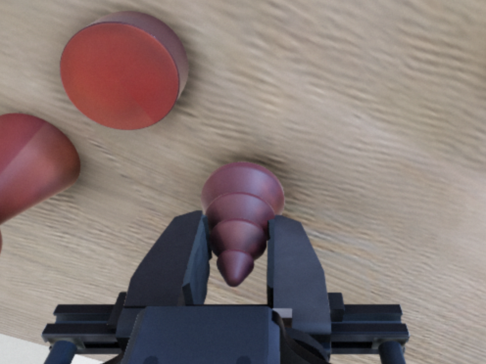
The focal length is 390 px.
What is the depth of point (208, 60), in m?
0.144
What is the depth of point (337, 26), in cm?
13.7
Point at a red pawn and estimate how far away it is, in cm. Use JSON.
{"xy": [37, 152], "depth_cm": 15.2}
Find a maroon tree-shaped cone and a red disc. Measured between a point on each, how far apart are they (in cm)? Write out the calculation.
Maroon tree-shaped cone: at (241, 214), depth ≈ 14.0 cm
Red disc: at (112, 72), depth ≈ 13.1 cm
Difference in the image plane ≈ 6.4 cm
Depth difference = 14.0 - 13.1 = 0.9 cm
Distance = sqrt(difference in the image plane^2 + depth difference^2) = sqrt(6.4^2 + 0.9^2) = 6.5 cm
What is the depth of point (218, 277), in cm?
21.2
